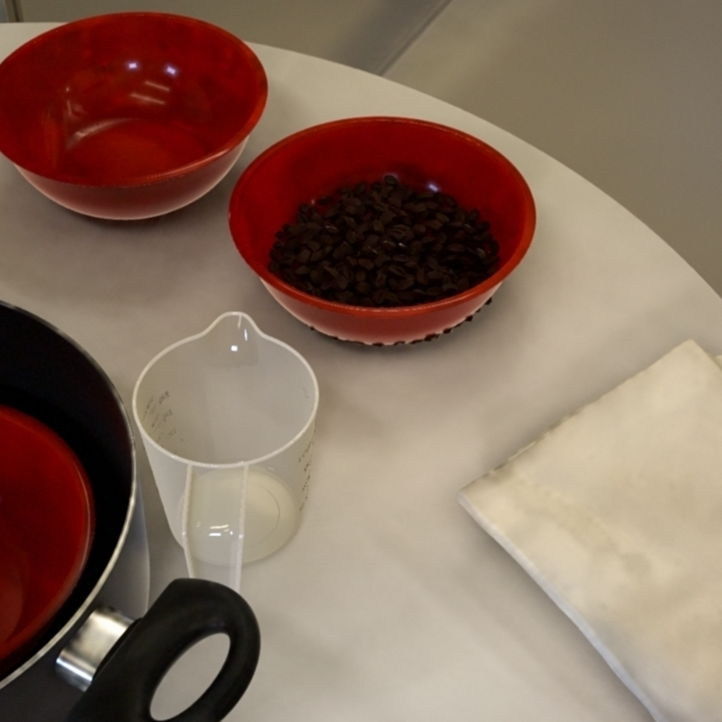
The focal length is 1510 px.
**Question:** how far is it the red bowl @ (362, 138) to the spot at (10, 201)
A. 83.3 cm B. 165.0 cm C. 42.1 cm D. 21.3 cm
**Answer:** D.

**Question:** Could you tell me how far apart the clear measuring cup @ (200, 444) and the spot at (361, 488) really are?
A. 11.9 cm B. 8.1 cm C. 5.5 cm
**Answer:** B.

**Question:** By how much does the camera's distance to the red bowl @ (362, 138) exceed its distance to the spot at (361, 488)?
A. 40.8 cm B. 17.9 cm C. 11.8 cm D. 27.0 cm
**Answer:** C.

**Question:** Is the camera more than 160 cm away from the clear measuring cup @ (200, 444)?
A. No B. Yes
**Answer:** A.

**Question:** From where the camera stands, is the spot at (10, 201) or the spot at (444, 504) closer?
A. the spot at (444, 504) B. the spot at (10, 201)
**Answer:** A.

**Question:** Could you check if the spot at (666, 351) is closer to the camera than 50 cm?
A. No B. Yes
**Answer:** A.

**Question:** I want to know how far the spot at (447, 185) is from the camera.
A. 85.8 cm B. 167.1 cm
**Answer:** A.

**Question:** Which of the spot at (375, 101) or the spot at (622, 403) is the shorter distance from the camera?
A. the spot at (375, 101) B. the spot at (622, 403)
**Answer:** B.

